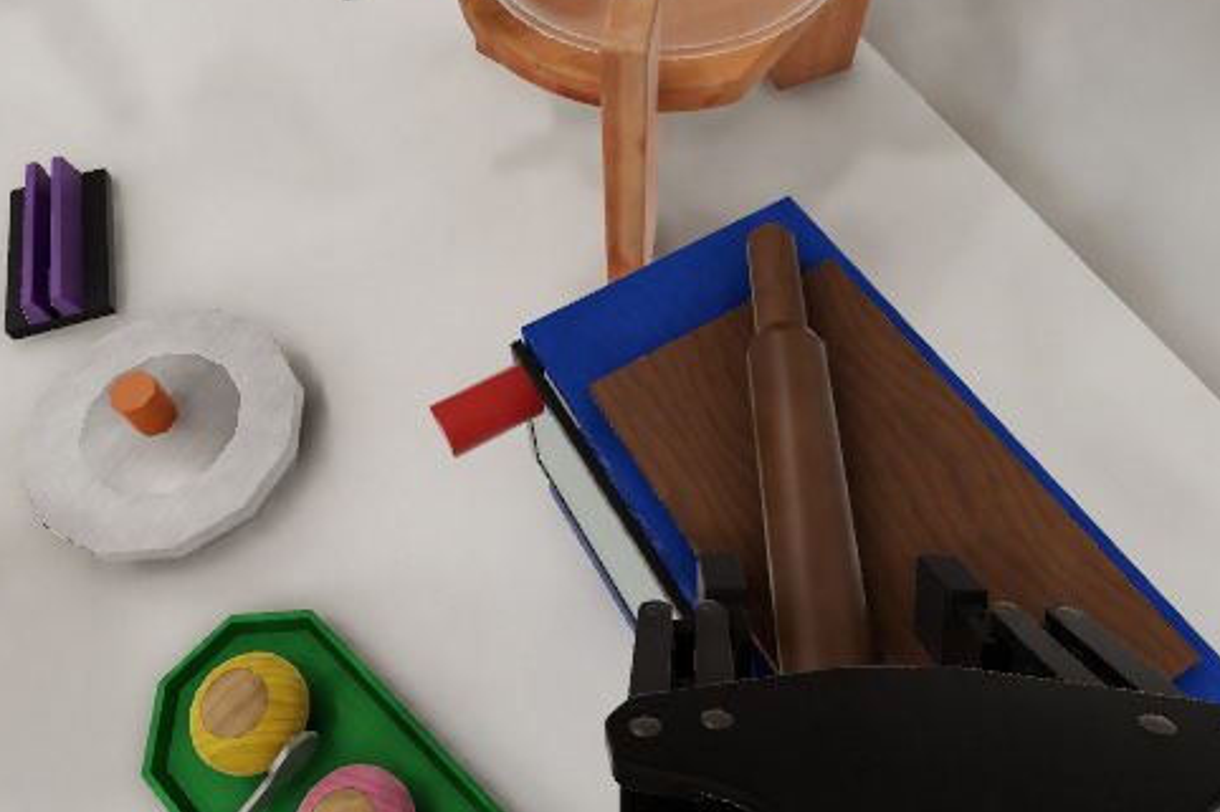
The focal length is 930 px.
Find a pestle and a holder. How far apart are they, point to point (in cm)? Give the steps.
Pestle: at (811, 585), depth ~ 19.0 cm
Holder: at (77, 233), depth ~ 41.8 cm
Difference in the image plane ~ 28.8 cm
Depth difference = 41.8 - 19.0 = 22.8 cm
Total distance = sqrt(difference in the image plane**2 + depth difference**2) = sqrt(28.8**2 + 22.8**2) = 36.7 cm
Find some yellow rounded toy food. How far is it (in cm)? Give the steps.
Position in the image: (251, 727)
Opposite edges: (207, 678), (285, 745)
Apparent size = sqrt((285 - 207)**2 + (745 - 678)**2) = 103 px
Physical size ~ 3.2 cm
Depth = focal length * physical size / apparent size = 930 * 3.2 / 103 = 28.9 cm
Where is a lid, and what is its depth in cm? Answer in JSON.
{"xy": [163, 395], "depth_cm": 33.7}
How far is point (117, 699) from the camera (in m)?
0.318
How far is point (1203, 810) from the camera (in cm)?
11.0
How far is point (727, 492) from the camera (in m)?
0.221
